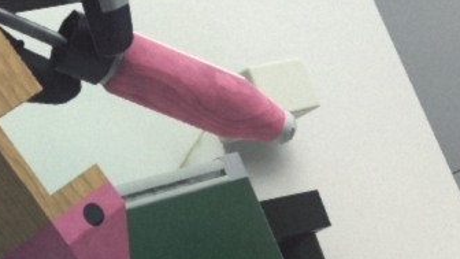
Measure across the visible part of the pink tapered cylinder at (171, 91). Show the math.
True span ≈ 2.7 cm
Opposite edges: (163, 114), (187, 54)
Span in the image = sqrt((187 - 163)^2 + (114 - 54)^2) = 65 px
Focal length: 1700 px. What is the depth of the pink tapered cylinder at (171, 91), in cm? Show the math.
Distance from the camera = focal length * true span / span in the image = 1700 * 2.7 / 65 = 70.6 cm
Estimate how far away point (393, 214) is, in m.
2.01
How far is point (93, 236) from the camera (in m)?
0.62
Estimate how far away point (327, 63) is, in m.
2.05
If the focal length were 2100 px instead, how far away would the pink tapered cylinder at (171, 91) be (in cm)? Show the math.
Distance from the camera = focal length * true span / span in the image = 2100 * 2.7 / 65 = 87.2 cm
